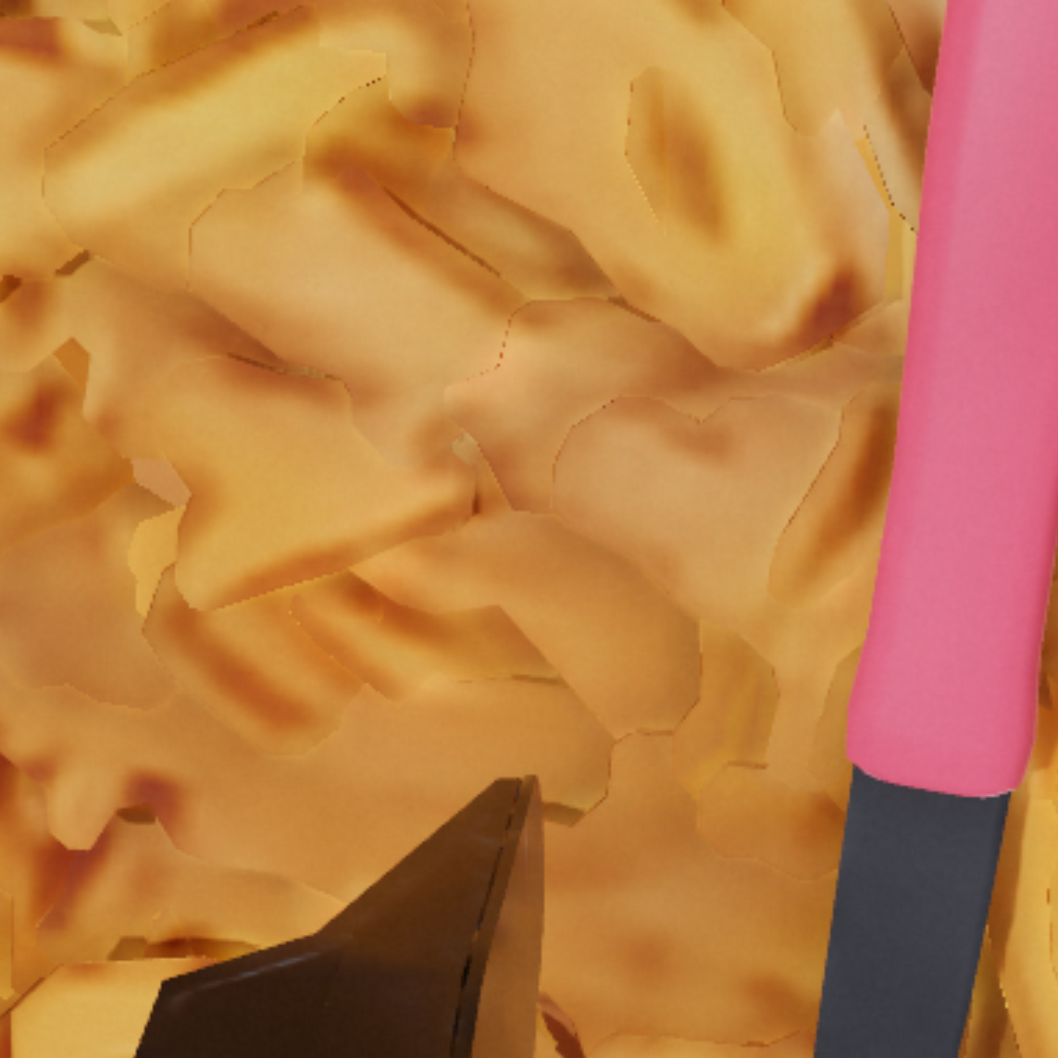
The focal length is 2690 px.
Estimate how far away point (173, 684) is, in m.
0.293
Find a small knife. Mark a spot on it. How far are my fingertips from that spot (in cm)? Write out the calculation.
Where the fingertips would meet: pixel (844, 820), depth ≈ 13.7 cm
Small knife: pixel (939, 620), depth ≈ 25.0 cm
Forward = object depth - fingertip depth = 25.0 - 13.7 = 11.3 cm
Right of the fingertips ≈ 0.9 cm
Down from the fingertips ≈ -1.6 cm
Total distance = √(forward² + right² + down²) = √(11.3² + 0.9² + (-1.6)²) = 11.4 cm
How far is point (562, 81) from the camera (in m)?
0.246
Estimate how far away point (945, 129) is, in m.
0.235
